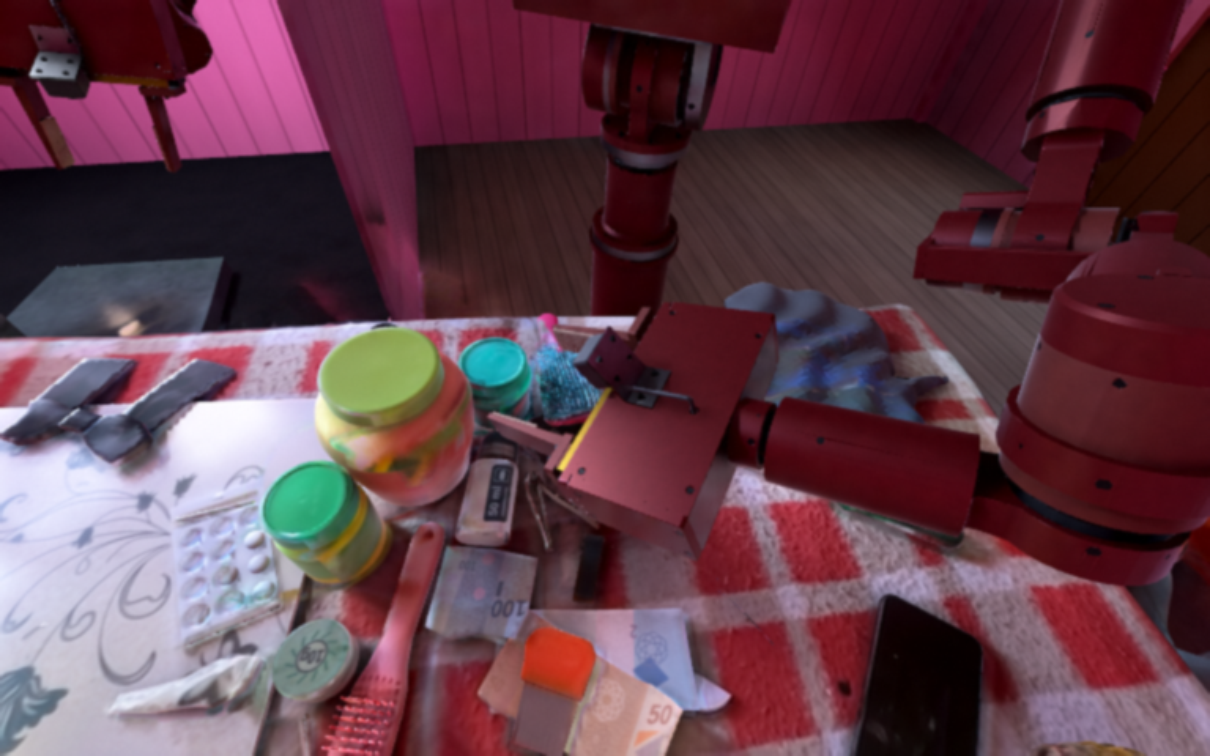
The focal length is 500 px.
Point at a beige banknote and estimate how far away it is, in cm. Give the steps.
Location: (634, 722)
Endpoints: (578, 703), (672, 736)
Apparent span = √((672 - 578)² + (736 - 703)²) = 100 px
Real span ≈ 6.6 cm
Depth = focal length × real span / apparent span = 500 × 6.6 / 100 = 33.0 cm
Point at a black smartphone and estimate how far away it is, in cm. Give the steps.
Location: (894, 711)
Endpoints: (863, 674), (981, 681)
Apparent span = √((981 - 863)² + (681 - 674)²) = 118 px
Real span ≈ 8.7 cm
Depth = focal length × real span / apparent span = 500 × 8.7 / 118 = 36.9 cm
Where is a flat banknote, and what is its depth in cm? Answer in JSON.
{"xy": [635, 632], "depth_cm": 37.7}
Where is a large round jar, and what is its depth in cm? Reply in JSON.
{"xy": [427, 451], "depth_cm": 36.5}
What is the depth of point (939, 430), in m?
0.222
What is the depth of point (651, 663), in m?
0.363
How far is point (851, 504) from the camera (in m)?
0.236
